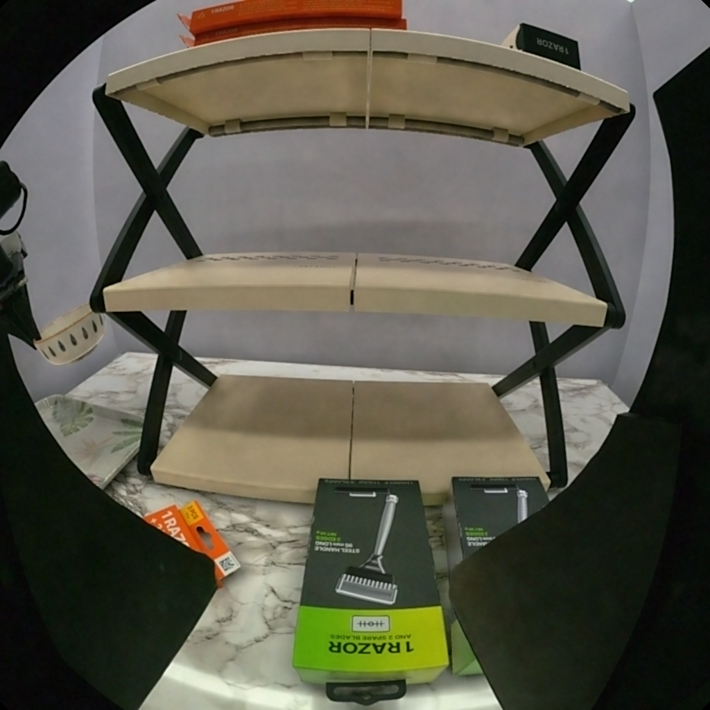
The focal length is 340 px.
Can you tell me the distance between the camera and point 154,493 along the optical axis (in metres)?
0.330

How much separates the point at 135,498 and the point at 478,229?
654 millimetres

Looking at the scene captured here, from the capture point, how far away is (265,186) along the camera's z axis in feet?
1.788

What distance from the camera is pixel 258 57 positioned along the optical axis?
18.7 centimetres

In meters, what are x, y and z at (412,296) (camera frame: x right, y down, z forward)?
(0.043, -0.044, 0.252)

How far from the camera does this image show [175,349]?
15.73 inches

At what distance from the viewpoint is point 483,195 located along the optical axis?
522 mm

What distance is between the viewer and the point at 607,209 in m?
0.498

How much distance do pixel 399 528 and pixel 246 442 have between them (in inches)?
8.66

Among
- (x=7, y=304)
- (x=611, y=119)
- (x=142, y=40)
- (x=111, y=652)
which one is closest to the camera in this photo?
(x=111, y=652)

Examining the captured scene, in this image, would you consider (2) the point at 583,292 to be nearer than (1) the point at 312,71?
No

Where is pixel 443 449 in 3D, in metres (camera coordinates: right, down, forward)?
(0.106, 0.114, 0.391)

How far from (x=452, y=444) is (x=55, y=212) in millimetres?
823

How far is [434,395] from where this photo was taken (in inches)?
20.22

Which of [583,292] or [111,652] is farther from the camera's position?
[583,292]

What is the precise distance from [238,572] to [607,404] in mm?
659

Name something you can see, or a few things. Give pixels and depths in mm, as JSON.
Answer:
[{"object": "cream container", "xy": [71, 328], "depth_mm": 309}]

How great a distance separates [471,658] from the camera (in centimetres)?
15.0
